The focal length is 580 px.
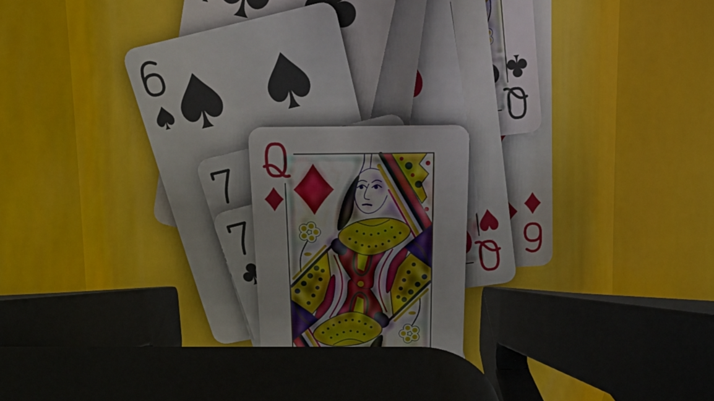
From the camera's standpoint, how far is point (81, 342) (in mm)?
82

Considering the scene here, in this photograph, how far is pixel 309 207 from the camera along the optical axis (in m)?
0.148

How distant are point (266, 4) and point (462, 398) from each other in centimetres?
13.4

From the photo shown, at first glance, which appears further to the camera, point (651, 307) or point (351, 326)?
point (351, 326)

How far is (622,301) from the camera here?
0.062 metres

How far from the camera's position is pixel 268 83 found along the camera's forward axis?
146 millimetres

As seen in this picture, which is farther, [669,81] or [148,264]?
[148,264]

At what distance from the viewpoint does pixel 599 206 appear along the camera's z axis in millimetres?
158

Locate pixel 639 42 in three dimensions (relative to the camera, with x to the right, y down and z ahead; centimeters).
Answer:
(6.7, -3.8, 13.7)

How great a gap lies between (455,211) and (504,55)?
4.7 centimetres

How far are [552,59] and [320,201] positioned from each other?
0.254ft

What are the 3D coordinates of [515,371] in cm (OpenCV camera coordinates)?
(2.9, 3.1, 10.5)

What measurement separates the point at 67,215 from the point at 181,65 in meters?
0.047

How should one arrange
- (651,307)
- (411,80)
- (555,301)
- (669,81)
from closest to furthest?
(651,307)
(555,301)
(669,81)
(411,80)

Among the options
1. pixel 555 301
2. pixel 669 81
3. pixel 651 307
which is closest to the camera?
pixel 651 307

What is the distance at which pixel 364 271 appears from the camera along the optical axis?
0.152 metres

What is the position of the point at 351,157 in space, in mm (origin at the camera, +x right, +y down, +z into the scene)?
(-1, -11, 144)

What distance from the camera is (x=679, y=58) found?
0.403ft

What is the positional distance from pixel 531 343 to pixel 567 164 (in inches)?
3.63

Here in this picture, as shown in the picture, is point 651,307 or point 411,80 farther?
point 411,80

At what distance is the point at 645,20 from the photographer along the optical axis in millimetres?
135

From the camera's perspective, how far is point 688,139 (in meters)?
0.121

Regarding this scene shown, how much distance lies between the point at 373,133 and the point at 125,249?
8.0 centimetres
